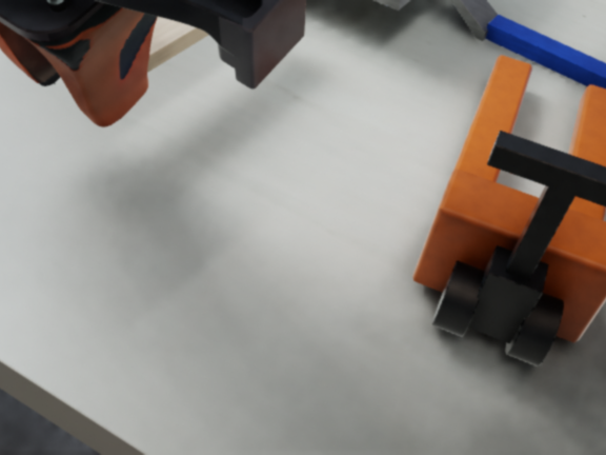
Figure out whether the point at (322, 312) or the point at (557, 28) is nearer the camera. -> point at (322, 312)
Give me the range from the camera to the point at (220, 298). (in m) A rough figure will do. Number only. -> 0.24
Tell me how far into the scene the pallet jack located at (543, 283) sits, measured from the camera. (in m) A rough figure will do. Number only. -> 0.22
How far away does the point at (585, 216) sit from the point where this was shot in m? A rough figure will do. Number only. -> 0.23
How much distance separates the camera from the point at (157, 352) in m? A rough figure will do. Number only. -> 0.23
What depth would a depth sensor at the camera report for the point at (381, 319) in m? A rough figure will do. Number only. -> 0.24
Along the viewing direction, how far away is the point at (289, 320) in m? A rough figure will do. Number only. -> 0.24
